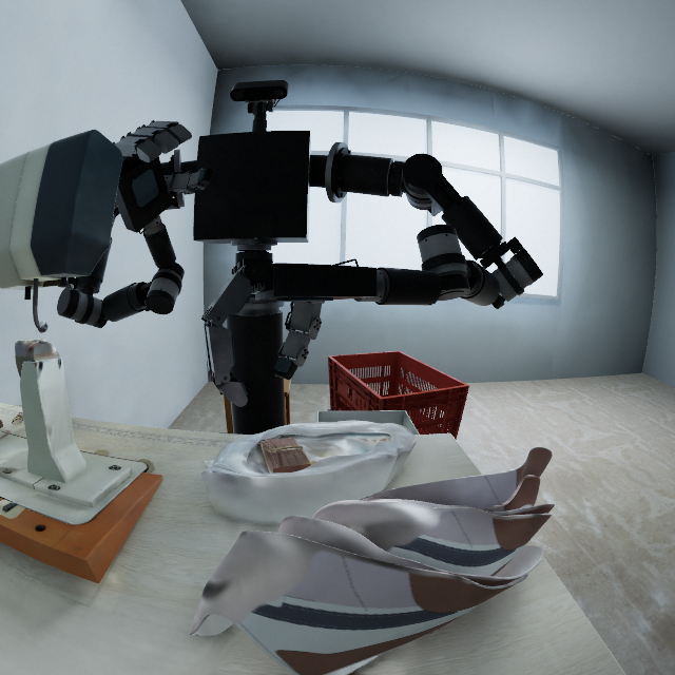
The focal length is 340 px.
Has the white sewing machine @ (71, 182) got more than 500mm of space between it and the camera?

No

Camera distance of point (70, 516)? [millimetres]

247mm

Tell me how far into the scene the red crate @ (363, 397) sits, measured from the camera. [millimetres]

1352mm

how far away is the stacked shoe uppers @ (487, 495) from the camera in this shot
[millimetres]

213mm

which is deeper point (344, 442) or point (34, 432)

Point (344, 442)

